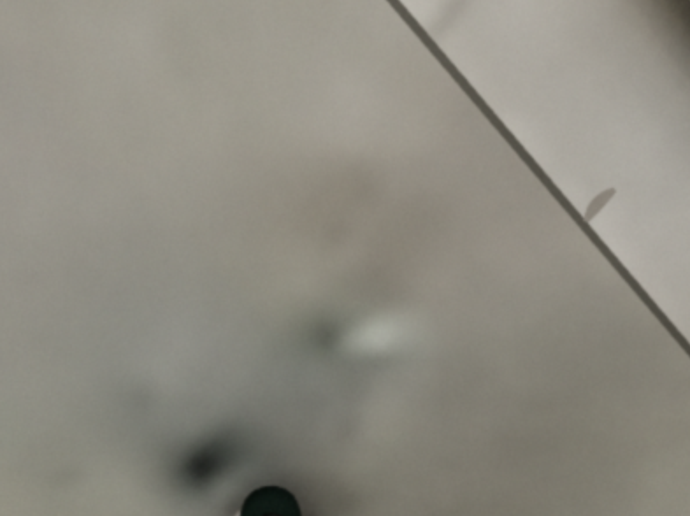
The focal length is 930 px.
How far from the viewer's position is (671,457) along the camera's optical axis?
0.399 feet

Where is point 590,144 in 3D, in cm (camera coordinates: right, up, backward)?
(2.7, 1.2, -10.3)

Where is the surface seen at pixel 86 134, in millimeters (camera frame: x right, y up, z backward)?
(-28, 13, -97)

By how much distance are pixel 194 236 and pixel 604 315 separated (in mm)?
49

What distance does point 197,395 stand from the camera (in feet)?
0.364

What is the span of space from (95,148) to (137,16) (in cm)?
1.5

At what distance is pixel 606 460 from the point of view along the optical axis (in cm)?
12.1

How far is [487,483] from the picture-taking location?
0.395ft

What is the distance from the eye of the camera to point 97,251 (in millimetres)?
102

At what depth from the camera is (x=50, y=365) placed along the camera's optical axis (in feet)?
0.352

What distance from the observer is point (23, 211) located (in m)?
0.099

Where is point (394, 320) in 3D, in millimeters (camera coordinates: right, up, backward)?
(6, -7, -110)

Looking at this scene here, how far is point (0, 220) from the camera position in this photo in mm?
100

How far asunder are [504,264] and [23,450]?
0.204 feet

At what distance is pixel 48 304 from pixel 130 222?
14 millimetres

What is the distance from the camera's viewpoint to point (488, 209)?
0.105m

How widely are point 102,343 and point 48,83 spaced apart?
0.031 metres
